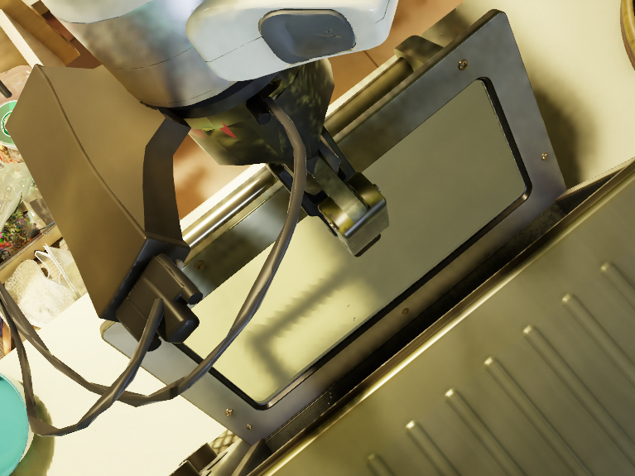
hey which is further back, the surface at (238, 228) or the surface at (141, 275)
Use a full sentence.
Ranking the surface at (238, 228) and the surface at (141, 275) by depth, the farther comes out as the surface at (238, 228).

From the surface at (241, 220), how far is the surface at (62, 83)? A rough figure will do. Use a full sentence.
Measured point to point, the surface at (241, 220) and the surface at (62, 83) are 16cm apart.

what depth is the surface at (62, 83) at
A rough figure will do. Use a full sentence.
Relative to the camera, the surface at (62, 83) sits at a depth of 28cm.

distance the surface at (141, 275) and the surface at (238, 228)
A rough figure will do. Use a full sentence.
The surface at (141, 275) and the surface at (238, 228) are 20cm apart.

Camera distance of the surface at (241, 220)? A rough figure will do. Use a full sentence.
The distance between the camera and the surface at (241, 220) comes out to 42cm.

Checking: how far is the surface at (502, 2) from my camera right now? A rough figure will do. Use a full sentence.
The camera sees the surface at (502, 2) at a depth of 64cm.

Give the depth of the surface at (131, 110) relative to the camera. A rough figure will do. Use a full sentence.
The z-distance from the camera to the surface at (131, 110) is 26cm.

